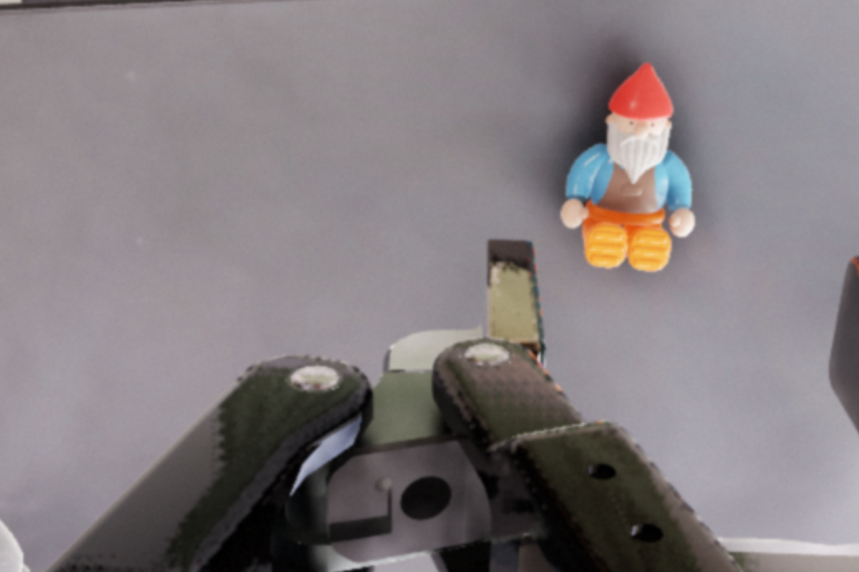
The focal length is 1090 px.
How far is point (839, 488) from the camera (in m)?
0.243
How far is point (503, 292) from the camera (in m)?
0.141
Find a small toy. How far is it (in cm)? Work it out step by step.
Position in the image: (614, 183)
Opposite edges: (567, 187), (679, 159)
Apparent size = √((679 − 567)² + (187 − 159)²) = 115 px
Real size ≈ 2.2 cm
Distance from the camera = focal length × real size ÷ apparent size = 1090 × 2.2 ÷ 115 = 20.9 cm
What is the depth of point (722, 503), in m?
0.245
